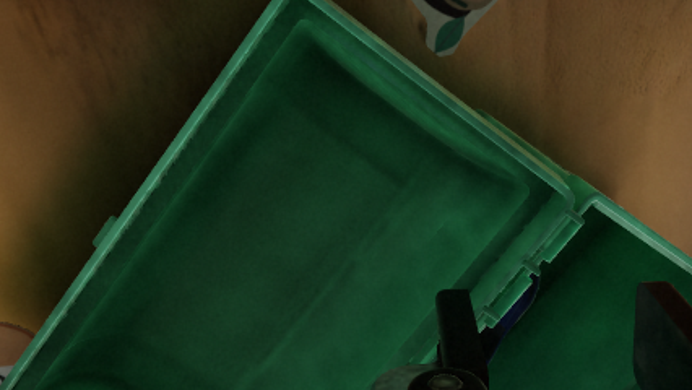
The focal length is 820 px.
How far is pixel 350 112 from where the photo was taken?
208mm

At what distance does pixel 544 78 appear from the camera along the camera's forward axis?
0.754ft

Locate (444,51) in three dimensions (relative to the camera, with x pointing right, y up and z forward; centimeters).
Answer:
(2.6, 3.8, 21.6)

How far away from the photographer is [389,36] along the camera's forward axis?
0.209 m

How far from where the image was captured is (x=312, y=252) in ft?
0.720

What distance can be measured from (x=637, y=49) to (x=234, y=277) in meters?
0.132

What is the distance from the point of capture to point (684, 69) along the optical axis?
24.3cm

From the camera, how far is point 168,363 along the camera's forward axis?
0.231 meters

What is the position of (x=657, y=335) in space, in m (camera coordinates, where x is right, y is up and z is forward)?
(0.058, -0.026, 0.149)

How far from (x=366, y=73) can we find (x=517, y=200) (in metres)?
0.046

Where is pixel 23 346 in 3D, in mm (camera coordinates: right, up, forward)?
(-84, -40, 224)

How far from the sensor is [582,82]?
0.768ft

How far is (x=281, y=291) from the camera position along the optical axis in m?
0.223

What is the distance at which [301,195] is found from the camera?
21.5 cm
